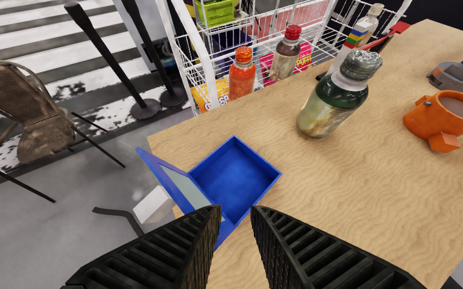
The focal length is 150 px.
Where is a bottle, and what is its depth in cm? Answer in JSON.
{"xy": [343, 99], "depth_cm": 19.3}
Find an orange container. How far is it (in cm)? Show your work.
Pixel: (445, 133)
Endpoints: (432, 95), (432, 149)
Apparent size = 149 - 95 = 54 px
Real size ≈ 9.3 cm
Depth = focal length * real size / apparent size = 150 * 9.3 / 54 = 25.8 cm
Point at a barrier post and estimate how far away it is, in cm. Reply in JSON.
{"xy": [173, 94], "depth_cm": 160.5}
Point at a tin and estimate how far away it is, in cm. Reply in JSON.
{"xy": [233, 169], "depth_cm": 23.9}
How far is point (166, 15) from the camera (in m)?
0.367
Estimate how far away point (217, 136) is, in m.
0.276
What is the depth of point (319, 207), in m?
0.213
